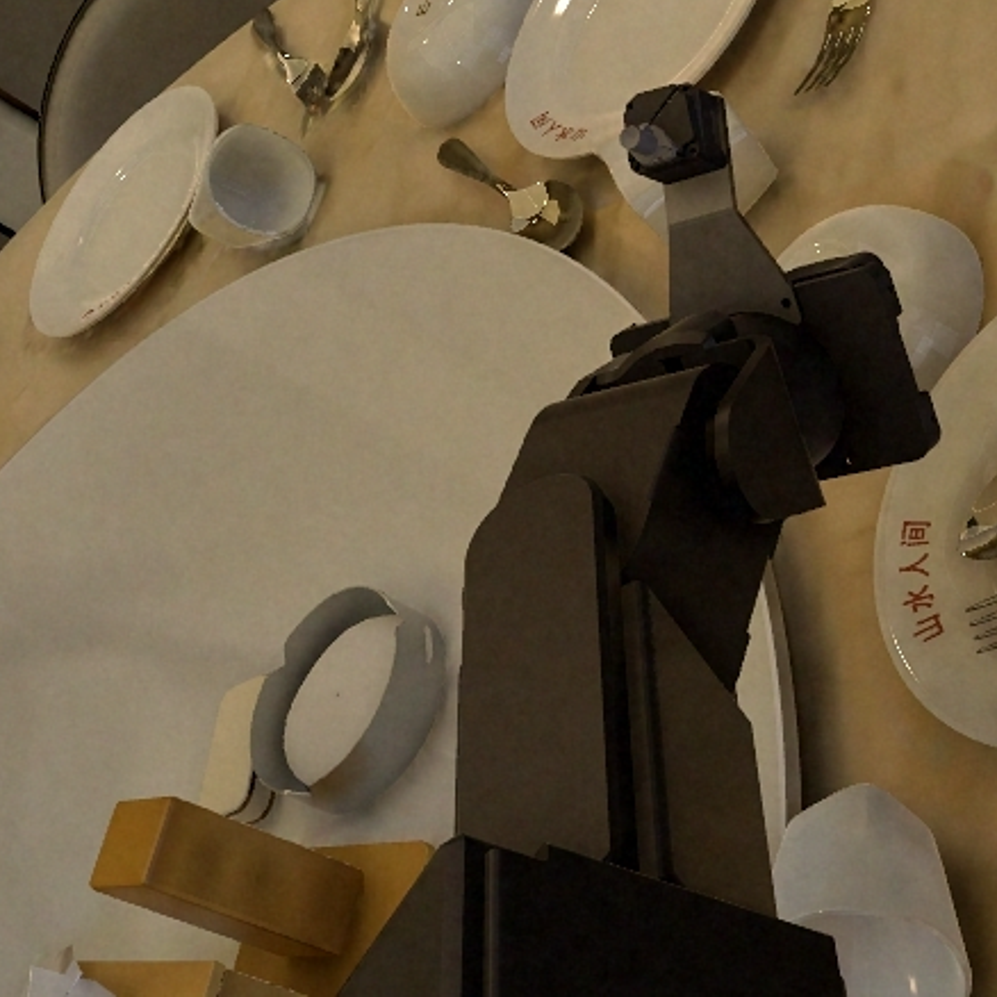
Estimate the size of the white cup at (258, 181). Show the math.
Actual size ≈ 7.8 cm
Edges: (237, 247), (275, 132)
Apparent size = √((275 - 237)² + (247 - 132)²) = 121 px
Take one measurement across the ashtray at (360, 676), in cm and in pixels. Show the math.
Actual size ≈ 9.7 cm
Edges: (299, 801), (399, 600)
Apparent size = √((399 - 299)² + (801 - 600)²) = 225 px
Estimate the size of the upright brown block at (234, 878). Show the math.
Actual size ≈ 10.8 cm
Edges: (105, 833), (350, 919)
Apparent size = √((350 - 105)² + (919 - 833)²) = 260 px
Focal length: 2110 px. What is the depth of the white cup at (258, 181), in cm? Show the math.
Depth = focal length · actual size / apparent size = 2110 · 7.8 / 121 = 136.0 cm
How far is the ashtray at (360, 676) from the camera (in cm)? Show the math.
Depth = focal length · actual size / apparent size = 2110 · 9.7 / 225 = 91.0 cm
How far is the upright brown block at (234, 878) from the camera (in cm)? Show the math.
Depth = focal length · actual size / apparent size = 2110 · 10.8 / 260 = 87.6 cm
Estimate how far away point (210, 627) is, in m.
1.113
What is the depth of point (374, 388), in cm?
111.6
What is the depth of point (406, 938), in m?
0.432
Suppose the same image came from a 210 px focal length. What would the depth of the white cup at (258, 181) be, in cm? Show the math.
Depth = focal length · actual size / apparent size = 210 · 7.8 / 121 = 13.5 cm
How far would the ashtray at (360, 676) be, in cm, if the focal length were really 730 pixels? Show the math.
Depth = focal length · actual size / apparent size = 730 · 9.7 / 225 = 31.5 cm
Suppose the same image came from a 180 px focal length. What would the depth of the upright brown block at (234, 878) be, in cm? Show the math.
Depth = focal length · actual size / apparent size = 180 · 10.8 / 260 = 7.5 cm
